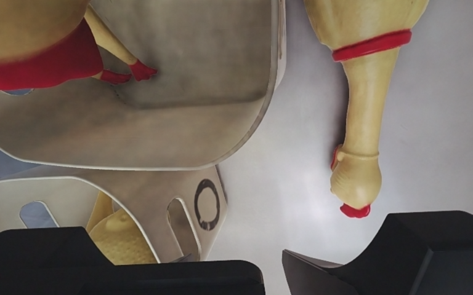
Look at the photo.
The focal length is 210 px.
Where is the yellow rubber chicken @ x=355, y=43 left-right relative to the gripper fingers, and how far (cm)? right: 8.3
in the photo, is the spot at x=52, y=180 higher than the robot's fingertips Yes
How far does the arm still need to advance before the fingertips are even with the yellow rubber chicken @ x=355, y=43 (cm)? 5.3
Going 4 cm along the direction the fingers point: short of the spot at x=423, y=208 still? Yes
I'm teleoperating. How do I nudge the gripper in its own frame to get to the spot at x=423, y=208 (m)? right: 0.202, then down: 0.018, then forward: 0.069
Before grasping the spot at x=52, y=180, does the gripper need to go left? Yes
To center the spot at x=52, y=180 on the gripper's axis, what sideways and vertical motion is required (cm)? left: 25.8, then down: 2.7
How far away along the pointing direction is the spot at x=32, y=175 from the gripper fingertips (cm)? 5.4
